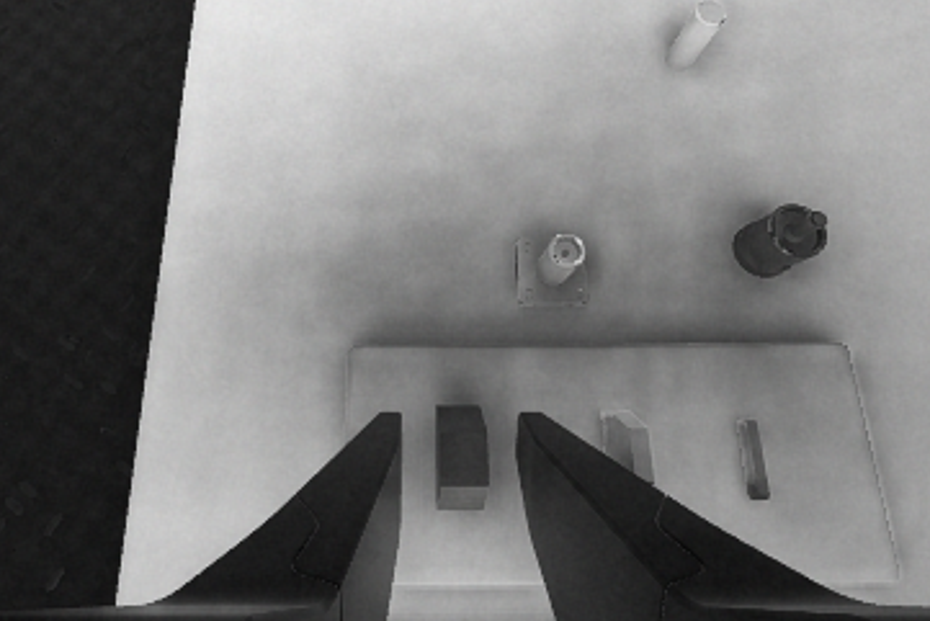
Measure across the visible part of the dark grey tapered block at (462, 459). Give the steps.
True size ≈ 2.1 cm
Edge pixels: (462, 405), (462, 509)
Size in the image = 509 − 405 = 104 px
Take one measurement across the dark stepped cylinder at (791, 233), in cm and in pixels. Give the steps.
True size ≈ 2.2 cm
Edge pixels: (739, 262), (824, 216)
Size in the image = √((824 − 739)² + (262 − 216)²) = 97 px
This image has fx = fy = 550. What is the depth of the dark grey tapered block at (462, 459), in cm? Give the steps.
Distance = focal length × true size ÷ size in the image = 550 × 2.1 ÷ 104 = 11.1 cm
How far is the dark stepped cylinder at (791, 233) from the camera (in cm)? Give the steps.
Distance = focal length × true size ÷ size in the image = 550 × 2.2 ÷ 97 = 12.5 cm
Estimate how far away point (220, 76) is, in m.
0.160
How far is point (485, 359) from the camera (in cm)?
12.8
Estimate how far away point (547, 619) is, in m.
0.120
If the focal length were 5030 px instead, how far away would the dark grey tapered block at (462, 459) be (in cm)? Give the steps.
Distance = focal length × true size ÷ size in the image = 5030 × 2.1 ÷ 104 = 101.6 cm
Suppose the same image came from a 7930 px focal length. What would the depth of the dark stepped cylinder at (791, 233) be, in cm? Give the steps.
Distance = focal length × true size ÷ size in the image = 7930 × 2.2 ÷ 97 = 179.9 cm
